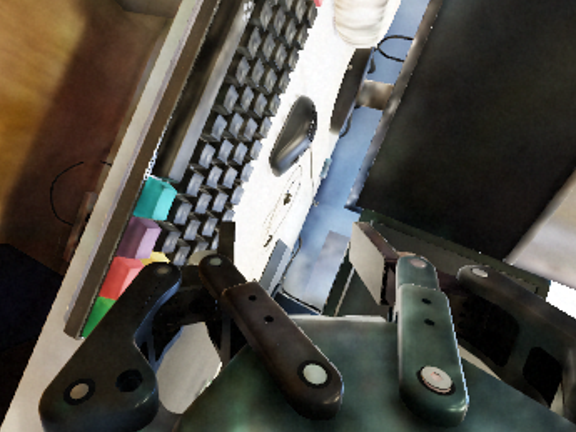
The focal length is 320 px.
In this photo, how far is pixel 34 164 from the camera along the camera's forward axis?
0.791 m

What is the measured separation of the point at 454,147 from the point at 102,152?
1036 millimetres

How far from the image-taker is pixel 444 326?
9.3 centimetres

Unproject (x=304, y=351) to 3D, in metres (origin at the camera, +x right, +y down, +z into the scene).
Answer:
(0.001, 0.030, 0.078)

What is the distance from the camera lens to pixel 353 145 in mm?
950

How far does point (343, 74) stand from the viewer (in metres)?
0.652

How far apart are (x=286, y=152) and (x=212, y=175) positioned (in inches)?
8.09

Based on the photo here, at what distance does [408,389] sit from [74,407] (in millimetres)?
68

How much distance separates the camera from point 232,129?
0.675ft

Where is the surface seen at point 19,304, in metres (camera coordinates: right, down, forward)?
(-0.565, 0.177, 0.581)

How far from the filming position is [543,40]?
61.0cm

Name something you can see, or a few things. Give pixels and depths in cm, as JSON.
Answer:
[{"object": "black keyboard", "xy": [251, 10], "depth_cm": 17.8}, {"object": "black computer mouse", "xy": [288, 154], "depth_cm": 40.2}, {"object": "black rectangular panel", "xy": [464, 144], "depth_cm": 71.1}]

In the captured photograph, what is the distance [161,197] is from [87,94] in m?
0.981

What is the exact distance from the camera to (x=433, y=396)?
74mm

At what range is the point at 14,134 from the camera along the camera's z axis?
705 mm

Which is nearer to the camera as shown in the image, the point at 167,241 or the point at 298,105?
the point at 167,241

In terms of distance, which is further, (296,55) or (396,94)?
(396,94)

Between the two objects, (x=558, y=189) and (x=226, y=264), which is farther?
(x=558, y=189)
